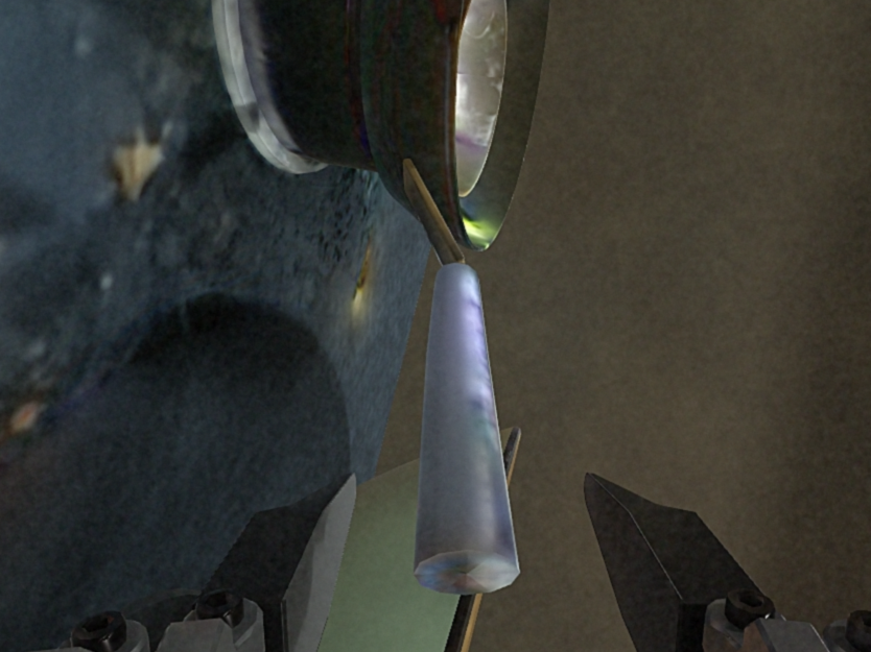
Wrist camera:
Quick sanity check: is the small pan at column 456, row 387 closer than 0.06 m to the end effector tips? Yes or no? yes
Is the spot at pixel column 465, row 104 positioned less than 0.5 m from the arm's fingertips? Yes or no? yes
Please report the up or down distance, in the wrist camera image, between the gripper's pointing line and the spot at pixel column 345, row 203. 0.073 m up
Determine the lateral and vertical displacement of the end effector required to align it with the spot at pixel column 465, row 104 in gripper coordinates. 0.003 m to the right and 0.129 m up
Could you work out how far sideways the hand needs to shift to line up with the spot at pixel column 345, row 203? 0.085 m to the left
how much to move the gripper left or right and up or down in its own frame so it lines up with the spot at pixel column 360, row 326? 0.087 m to the left and 0.032 m down
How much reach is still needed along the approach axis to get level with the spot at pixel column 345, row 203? 0.334 m
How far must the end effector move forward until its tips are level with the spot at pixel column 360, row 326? 0.403 m
